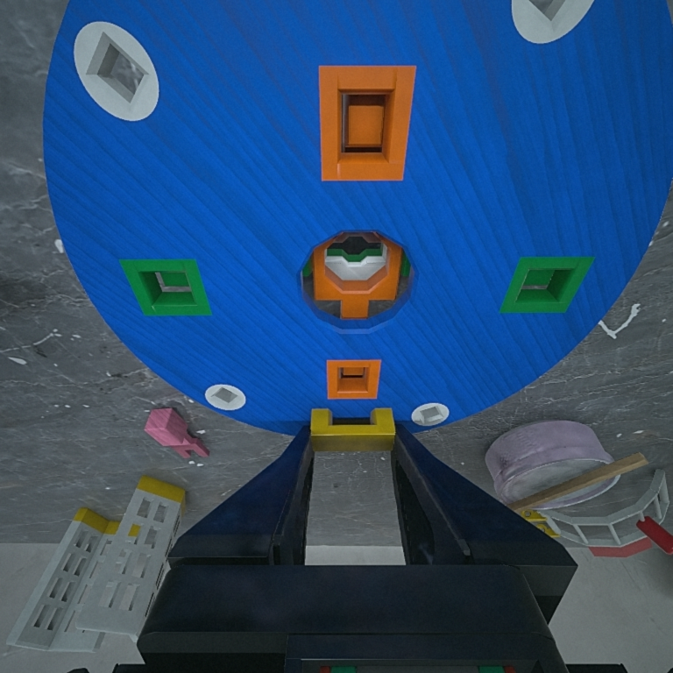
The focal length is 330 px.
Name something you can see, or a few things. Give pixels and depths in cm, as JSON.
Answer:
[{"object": "white slotted panels", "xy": [38, 633], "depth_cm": 28.9}]

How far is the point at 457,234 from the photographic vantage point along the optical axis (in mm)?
91

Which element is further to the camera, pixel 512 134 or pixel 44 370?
pixel 44 370

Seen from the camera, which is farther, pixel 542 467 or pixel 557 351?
pixel 542 467

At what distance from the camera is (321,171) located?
3.18 inches

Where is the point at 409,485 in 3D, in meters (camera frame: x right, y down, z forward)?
(0.028, 0.058, 0.128)

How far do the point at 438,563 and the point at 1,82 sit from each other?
210 millimetres

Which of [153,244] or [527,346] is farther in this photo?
[527,346]

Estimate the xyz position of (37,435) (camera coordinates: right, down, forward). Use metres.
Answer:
(-0.239, 0.079, 0.264)

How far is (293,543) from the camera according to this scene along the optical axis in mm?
115

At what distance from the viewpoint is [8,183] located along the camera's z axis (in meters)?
0.140

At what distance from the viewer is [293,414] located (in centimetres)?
14.2

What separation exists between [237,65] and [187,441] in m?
0.250

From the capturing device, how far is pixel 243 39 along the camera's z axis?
0.065 m

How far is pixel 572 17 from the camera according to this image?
6.4cm

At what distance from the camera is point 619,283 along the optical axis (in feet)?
0.335

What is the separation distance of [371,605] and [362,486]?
28.8 cm

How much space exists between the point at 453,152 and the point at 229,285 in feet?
0.231
